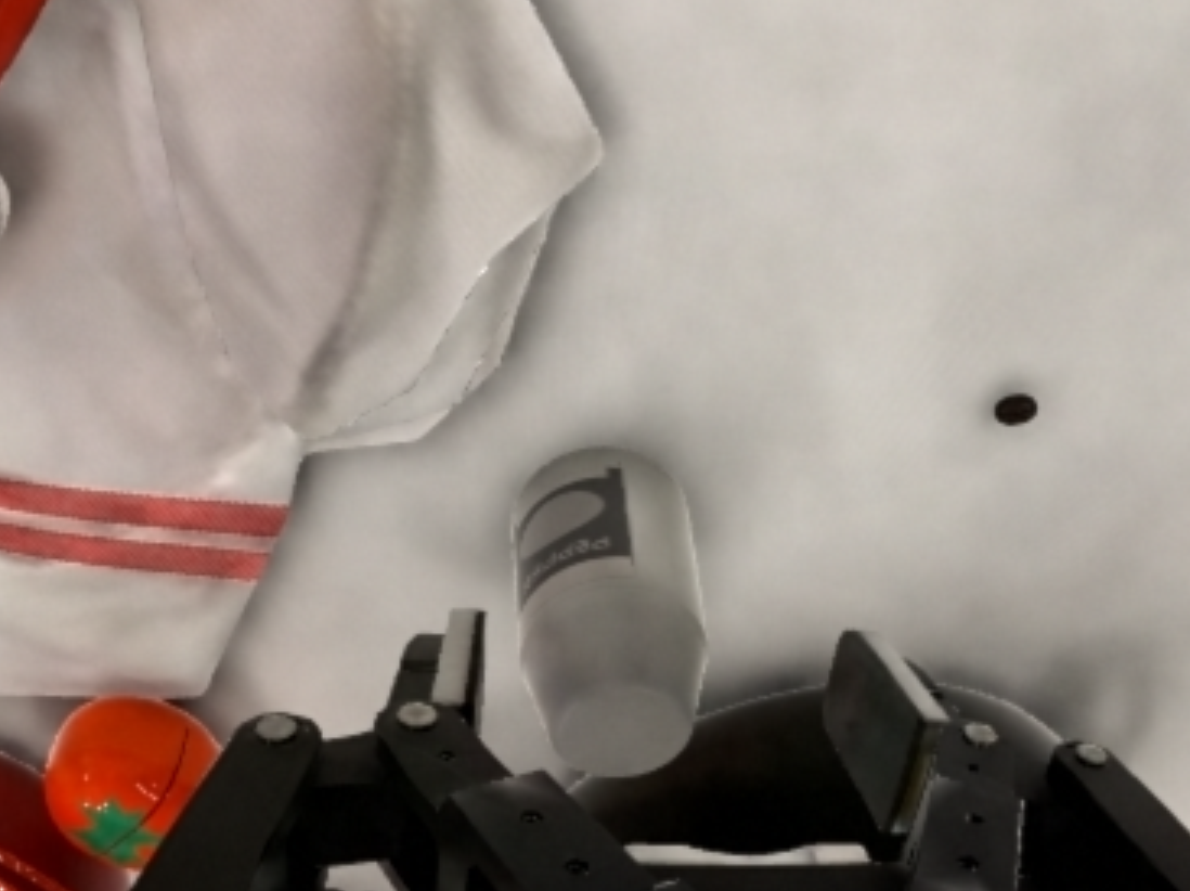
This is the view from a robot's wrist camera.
the light grey container span across - 0.04m
the light grey container camera distance - 0.16m
